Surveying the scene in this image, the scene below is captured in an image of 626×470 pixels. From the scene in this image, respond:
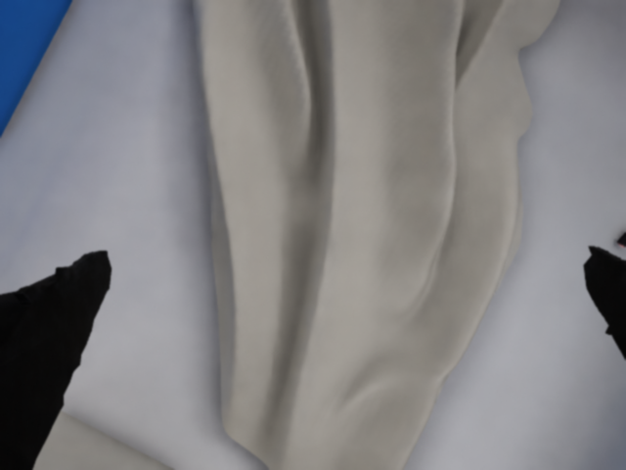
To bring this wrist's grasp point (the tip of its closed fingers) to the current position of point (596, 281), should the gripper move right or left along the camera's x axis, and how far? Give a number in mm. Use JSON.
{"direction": "right", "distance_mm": 47}

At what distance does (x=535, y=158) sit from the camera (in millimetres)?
234

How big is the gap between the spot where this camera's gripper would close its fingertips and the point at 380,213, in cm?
8.4

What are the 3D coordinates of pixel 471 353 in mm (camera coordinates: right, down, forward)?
(60, 45, 235)

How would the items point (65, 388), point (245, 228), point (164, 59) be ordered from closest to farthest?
point (65, 388) < point (245, 228) < point (164, 59)

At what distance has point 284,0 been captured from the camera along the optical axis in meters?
0.208

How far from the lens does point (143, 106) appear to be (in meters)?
0.230

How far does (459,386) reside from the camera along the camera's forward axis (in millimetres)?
236

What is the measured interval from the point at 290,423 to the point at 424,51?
0.130 m

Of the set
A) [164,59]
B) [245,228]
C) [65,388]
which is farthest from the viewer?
[164,59]

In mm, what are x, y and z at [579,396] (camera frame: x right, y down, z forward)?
(101, 61, 237)

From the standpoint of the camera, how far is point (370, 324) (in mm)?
221

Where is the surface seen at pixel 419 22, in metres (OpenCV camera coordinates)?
(0.036, -0.071, 0.211)

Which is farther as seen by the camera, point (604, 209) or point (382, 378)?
point (604, 209)

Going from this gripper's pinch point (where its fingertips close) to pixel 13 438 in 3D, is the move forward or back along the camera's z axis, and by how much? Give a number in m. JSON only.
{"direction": "back", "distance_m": 0.052}

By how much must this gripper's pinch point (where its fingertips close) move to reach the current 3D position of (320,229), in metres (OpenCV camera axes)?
(-0.005, -0.004, 0.078)

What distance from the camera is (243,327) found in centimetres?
20.5

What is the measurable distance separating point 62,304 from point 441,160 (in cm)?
13.6

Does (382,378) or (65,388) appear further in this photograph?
(382,378)

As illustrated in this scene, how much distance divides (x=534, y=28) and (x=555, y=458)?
0.159 metres

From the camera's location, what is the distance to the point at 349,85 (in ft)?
0.664

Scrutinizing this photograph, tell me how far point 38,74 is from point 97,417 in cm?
12.7

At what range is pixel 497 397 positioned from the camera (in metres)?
0.236

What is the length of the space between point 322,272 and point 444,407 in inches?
3.10

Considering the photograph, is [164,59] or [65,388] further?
[164,59]

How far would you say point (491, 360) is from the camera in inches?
9.28

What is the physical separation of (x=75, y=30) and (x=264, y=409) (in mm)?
152
